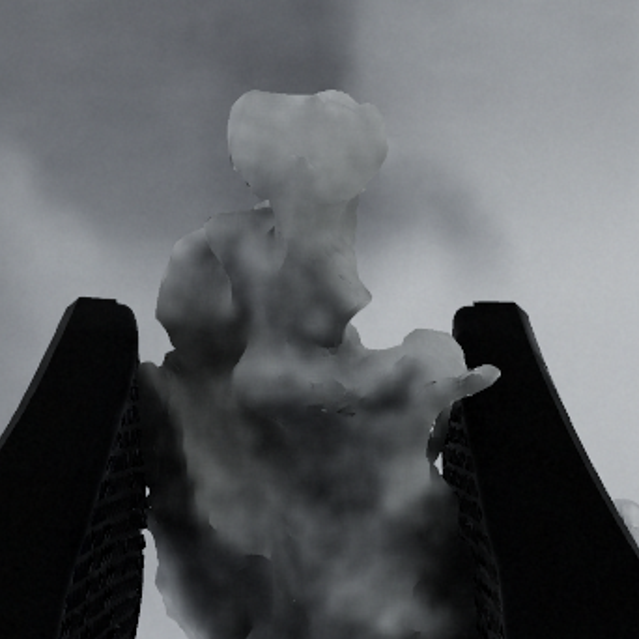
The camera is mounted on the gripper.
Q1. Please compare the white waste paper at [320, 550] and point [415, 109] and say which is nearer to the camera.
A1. The white waste paper at [320, 550]

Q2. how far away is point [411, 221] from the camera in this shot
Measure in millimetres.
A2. About 185 millimetres

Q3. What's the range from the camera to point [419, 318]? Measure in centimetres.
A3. About 19.7 centimetres

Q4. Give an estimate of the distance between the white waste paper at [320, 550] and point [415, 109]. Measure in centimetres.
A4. About 6.0 centimetres

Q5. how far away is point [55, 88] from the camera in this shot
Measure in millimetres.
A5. About 168 millimetres

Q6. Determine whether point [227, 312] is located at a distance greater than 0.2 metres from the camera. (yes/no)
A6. No

